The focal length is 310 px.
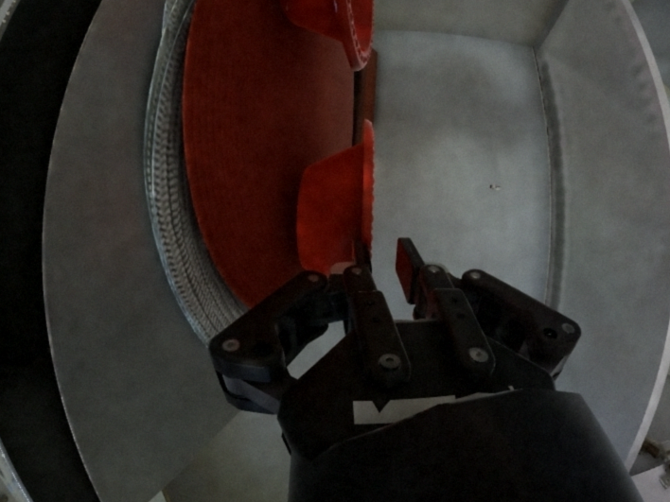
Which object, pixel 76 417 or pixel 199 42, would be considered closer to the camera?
pixel 76 417

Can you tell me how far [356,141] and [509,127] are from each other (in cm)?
29.0

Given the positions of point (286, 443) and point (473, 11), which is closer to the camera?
point (286, 443)

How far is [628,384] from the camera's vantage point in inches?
7.73

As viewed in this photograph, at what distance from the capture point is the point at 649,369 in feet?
0.558

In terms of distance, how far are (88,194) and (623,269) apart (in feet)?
1.469

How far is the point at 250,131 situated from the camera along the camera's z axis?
0.147 meters

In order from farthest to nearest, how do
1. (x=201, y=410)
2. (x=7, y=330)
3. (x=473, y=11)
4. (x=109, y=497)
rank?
(x=473, y=11)
(x=201, y=410)
(x=109, y=497)
(x=7, y=330)

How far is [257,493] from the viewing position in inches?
21.86

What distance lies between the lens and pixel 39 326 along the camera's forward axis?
59 mm

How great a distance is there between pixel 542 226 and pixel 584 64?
288mm

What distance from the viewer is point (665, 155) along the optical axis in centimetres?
16.3

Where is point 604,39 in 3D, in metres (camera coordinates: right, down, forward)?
(0.358, -0.280, 0.219)

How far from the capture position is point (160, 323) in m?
0.111

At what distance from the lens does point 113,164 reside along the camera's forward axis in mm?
79

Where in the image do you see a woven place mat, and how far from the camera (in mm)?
[181,8], 85 mm

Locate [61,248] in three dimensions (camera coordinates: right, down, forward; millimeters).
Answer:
(-79, 0, 63)

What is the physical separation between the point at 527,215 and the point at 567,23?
0.355 m
